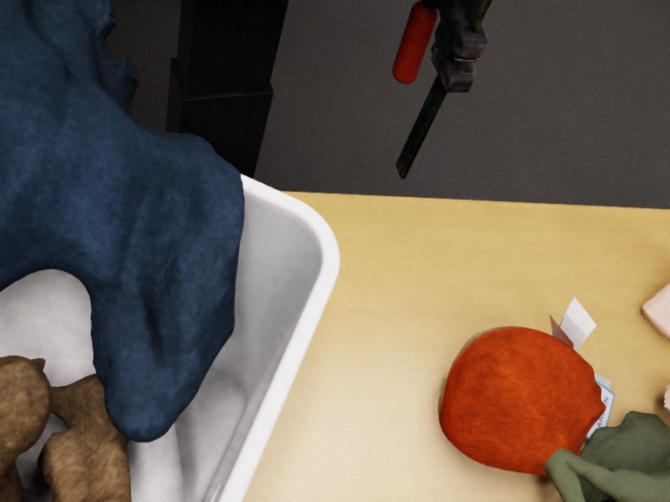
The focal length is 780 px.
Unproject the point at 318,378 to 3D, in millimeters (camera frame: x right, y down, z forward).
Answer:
(-9, 71, 430)

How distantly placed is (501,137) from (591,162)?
20.2cm

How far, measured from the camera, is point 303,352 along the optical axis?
260 mm

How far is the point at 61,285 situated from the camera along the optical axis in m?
0.321

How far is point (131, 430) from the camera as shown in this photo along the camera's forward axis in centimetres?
27.7

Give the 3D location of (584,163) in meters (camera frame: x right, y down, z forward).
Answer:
(0.519, -0.183, 1.621)

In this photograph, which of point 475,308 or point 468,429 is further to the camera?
point 475,308

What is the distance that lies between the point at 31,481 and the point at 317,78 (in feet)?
4.413

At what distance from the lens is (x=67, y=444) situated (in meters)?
0.288

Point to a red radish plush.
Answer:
(524, 394)

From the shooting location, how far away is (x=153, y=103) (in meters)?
1.443

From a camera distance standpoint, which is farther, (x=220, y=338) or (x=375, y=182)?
(x=375, y=182)

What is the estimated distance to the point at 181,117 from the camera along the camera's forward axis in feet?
2.181

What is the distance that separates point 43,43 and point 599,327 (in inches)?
14.43

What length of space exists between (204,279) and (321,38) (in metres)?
1.428

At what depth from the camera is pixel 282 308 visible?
33.3 cm

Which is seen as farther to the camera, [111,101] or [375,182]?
[375,182]

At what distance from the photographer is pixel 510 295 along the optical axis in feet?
1.601
